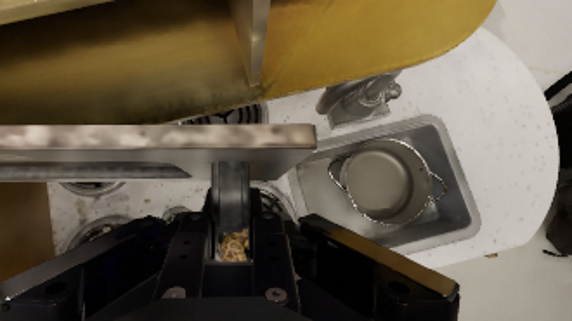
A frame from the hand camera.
the metal pot distance to camera (centimeters) = 58.3
real width of the metal pot (centimeters) = 13.6
